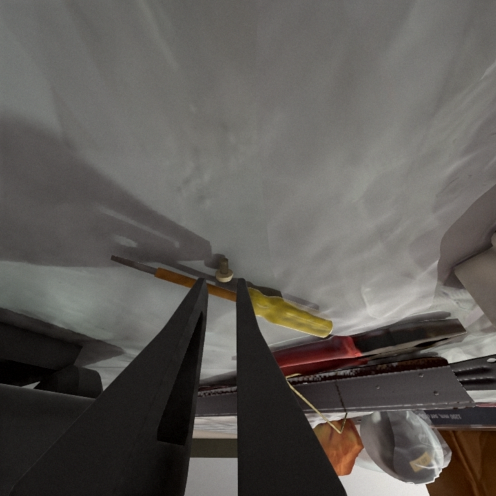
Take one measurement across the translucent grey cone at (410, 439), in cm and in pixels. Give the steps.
True size ≈ 12.2 cm
Edges: (375, 464), (433, 424)
Size in the image = √((433 - 375)² + (464 - 424)²) = 70 px
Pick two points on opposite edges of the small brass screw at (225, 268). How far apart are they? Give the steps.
True size ≈ 1.2 cm
Edges: (221, 281), (228, 260)
Size in the image = √((228 - 221)² + (281 - 260)²) = 22 px
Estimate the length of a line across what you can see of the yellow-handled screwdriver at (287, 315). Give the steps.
True size ≈ 1.5 cm
Edges: (284, 326), (291, 304)
Size in the image = √((291 - 284)² + (326 - 304)²) = 23 px
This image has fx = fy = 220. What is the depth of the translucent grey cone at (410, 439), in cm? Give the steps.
Depth = focal length · true size / size in the image = 220 · 12.2 / 70 = 38.3 cm
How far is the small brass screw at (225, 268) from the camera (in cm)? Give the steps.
Depth = focal length · true size / size in the image = 220 · 1.2 / 22 = 12.0 cm
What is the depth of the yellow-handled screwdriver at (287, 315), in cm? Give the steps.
Depth = focal length · true size / size in the image = 220 · 1.5 / 23 = 14.3 cm
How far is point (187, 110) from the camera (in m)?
0.069
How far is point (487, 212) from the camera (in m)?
0.097
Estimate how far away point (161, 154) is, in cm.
7.9
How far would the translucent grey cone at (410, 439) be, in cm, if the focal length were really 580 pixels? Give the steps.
Depth = focal length · true size / size in the image = 580 · 12.2 / 70 = 101.1 cm
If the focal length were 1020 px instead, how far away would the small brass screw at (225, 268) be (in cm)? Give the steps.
Depth = focal length · true size / size in the image = 1020 · 1.2 / 22 = 55.6 cm
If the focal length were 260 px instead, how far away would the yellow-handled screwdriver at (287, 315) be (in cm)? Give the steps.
Depth = focal length · true size / size in the image = 260 · 1.5 / 23 = 17.0 cm
